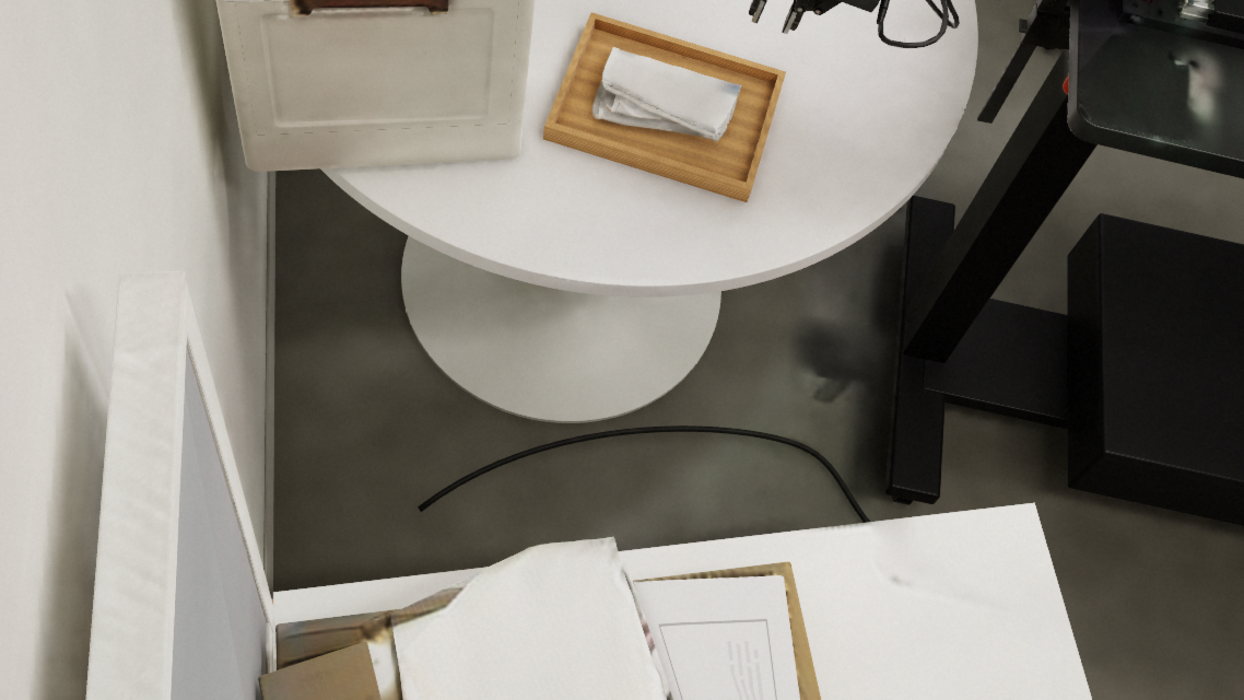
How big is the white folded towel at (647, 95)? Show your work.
Physical size ≈ 15.0 cm
Edge pixels: (601, 81), (729, 120)
Size in pixels = √((729 - 601)² + (120 - 81)²) = 134 px
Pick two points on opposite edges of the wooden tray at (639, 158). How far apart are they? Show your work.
Physical size ≈ 23.9 cm
Edge pixels: (544, 129), (749, 193)
Size in pixels = √((749 - 544)² + (193 - 129)²) = 215 px
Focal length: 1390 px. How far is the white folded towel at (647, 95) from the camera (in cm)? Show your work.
Distance from the camera = focal length × physical size / size in pixels = 1390 × 15.0 / 134 = 155.6 cm
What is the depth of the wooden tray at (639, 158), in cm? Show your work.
Distance from the camera = focal length × physical size / size in pixels = 1390 × 23.9 / 215 = 154.5 cm
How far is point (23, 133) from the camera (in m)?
0.700
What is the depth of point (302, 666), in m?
1.091
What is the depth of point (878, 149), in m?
1.610
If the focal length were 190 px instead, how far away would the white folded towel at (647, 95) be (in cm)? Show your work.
Distance from the camera = focal length × physical size / size in pixels = 190 × 15.0 / 134 = 21.3 cm
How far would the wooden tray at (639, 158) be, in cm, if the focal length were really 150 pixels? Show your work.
Distance from the camera = focal length × physical size / size in pixels = 150 × 23.9 / 215 = 16.7 cm
